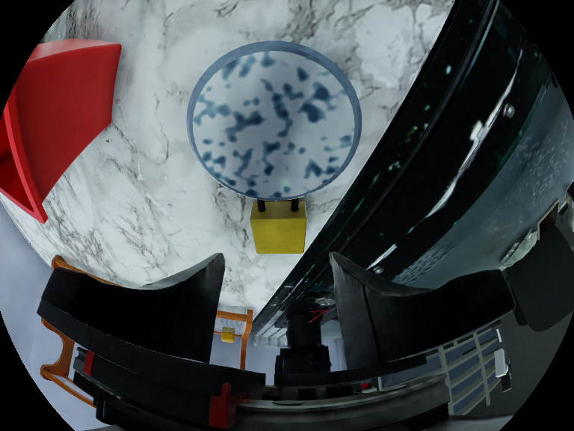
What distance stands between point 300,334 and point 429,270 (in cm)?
24.1

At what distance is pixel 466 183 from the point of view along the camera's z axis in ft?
0.49

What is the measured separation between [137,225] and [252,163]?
199mm

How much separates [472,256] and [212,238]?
41.5cm

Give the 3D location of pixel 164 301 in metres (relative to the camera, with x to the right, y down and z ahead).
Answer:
(-0.048, 0.033, 0.066)

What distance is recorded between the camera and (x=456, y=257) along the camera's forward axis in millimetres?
258

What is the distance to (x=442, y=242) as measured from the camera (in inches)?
8.85

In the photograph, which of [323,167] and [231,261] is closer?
[323,167]

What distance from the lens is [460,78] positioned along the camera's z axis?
3.75 inches

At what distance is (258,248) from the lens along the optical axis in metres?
0.18

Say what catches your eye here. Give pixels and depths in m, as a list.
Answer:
- padlock [287, 229]: 0.164 m

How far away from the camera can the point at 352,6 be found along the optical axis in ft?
0.23

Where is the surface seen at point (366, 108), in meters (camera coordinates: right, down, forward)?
(0.052, -0.070, 0.116)

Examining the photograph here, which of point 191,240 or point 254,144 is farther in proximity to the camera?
point 191,240

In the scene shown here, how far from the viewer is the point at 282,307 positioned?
1.188 feet

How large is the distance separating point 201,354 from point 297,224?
113mm

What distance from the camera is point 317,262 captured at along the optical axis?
24.5 cm

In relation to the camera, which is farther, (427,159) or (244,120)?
(427,159)
